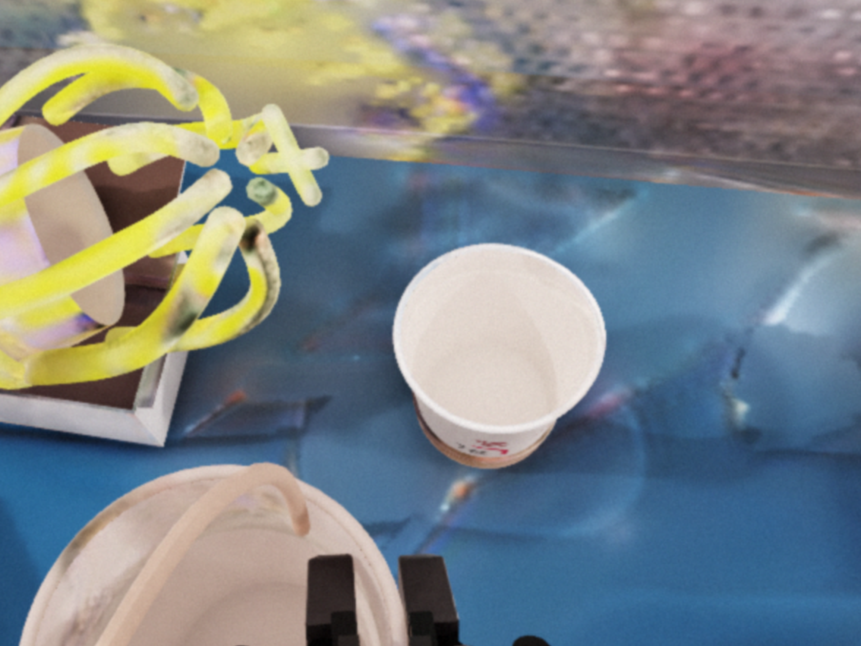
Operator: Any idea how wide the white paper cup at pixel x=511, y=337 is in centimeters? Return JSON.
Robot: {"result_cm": 6.8}
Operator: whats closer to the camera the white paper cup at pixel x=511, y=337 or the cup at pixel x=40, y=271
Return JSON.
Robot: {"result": "cup"}
